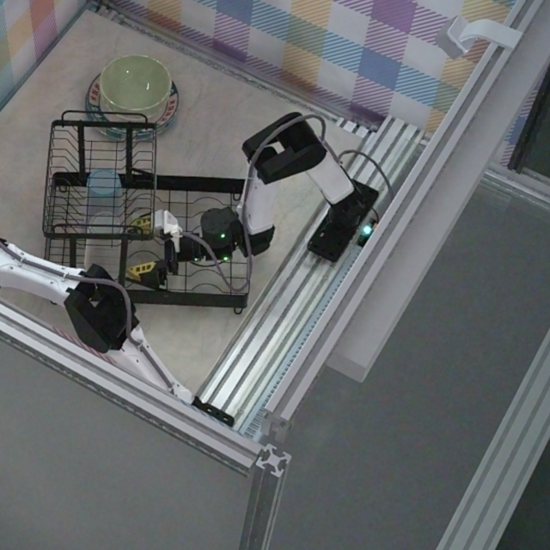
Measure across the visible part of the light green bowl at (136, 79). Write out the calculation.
Real size ≈ 15.7 cm
Opposite edges: (99, 78), (170, 90)
Size in the image = √((170 - 99)² + (90 - 78)²) = 72 px
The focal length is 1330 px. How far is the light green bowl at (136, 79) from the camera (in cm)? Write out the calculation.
Depth = focal length · real size / size in the image = 1330 · 15.7 / 72 = 290.0 cm
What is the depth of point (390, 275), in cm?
155.7
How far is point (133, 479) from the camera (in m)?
1.775
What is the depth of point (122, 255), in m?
2.483
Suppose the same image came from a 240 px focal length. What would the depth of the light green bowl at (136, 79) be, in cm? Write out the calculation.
Depth = focal length · real size / size in the image = 240 · 15.7 / 72 = 52.3 cm
